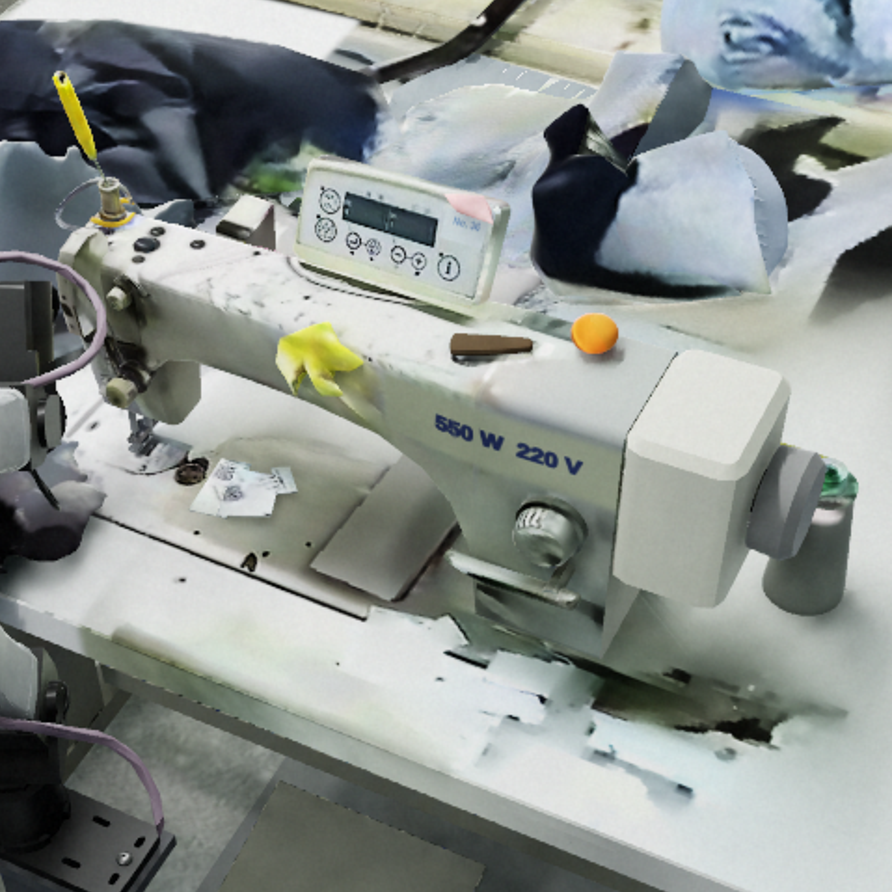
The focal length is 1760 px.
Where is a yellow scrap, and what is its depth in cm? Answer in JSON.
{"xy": [319, 339], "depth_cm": 129.5}
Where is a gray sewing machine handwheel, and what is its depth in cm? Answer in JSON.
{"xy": [796, 501], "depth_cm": 119.9}
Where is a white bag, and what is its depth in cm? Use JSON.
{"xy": [706, 190], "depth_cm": 161.6}
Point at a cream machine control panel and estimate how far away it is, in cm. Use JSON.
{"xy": [347, 198], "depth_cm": 131.4}
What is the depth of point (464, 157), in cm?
179.7
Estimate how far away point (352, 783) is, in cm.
222.4
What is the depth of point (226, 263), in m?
1.361
